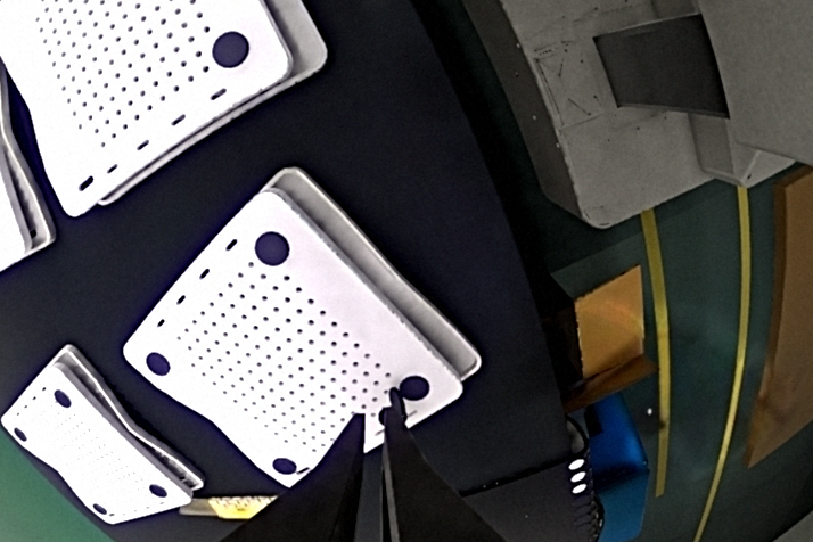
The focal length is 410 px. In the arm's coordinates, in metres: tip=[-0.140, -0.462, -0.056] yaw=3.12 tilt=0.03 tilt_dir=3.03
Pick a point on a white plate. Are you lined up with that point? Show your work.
White plate: pixel (166, 366)
Where the gripper would land: (376, 355)
Offset right in the image ≈ -0.084 m
Offset up in the image ≈ -0.011 m
Image right, in the arm's axes = (cos(yaw), sin(yaw)) = (cos(3.12), sin(3.12)) = (-1.000, 0.022)
Image up, in the arm's axes = (-sin(yaw), cos(yaw)) = (-0.022, -1.000)
Move = offset right × image right + offset up × image up = -0.084 × (-1.000, 0.022) + (-0.011) × (-0.022, -1.000) = (0.084, 0.009) m
Target = tip + move = (-0.140, -0.462) + (0.084, 0.009) = (-0.056, -0.453) m
Length of the move = √(0.084² + 0.009²) = 0.084 m
Lined up (within 0.02 m)? 0.084 ≥ 0.02, so no
